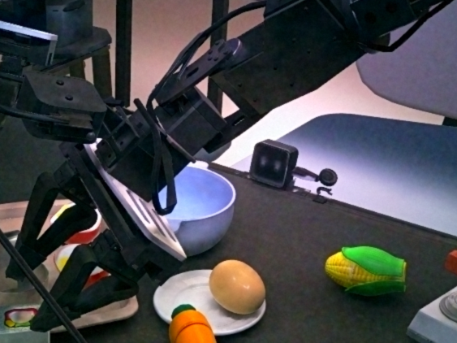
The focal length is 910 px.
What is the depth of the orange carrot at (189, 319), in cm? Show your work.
True span ≈ 2.9 cm
Edges: (169, 326), (203, 316)
Span in the image = √((203 - 169)² + (326 - 316)²) = 35 px
Distance from the camera = focal length · true span / span in the image = 910 · 2.9 / 35 = 75.4 cm
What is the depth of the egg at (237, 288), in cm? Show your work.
True span ≈ 5.4 cm
Edges: (215, 266), (258, 308)
Span in the image = √((258 - 215)² + (308 - 266)²) = 60 px
Distance from the camera = focal length · true span / span in the image = 910 · 5.4 / 60 = 81.9 cm
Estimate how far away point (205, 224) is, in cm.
86.4
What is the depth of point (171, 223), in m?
0.85
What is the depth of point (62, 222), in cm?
69.2
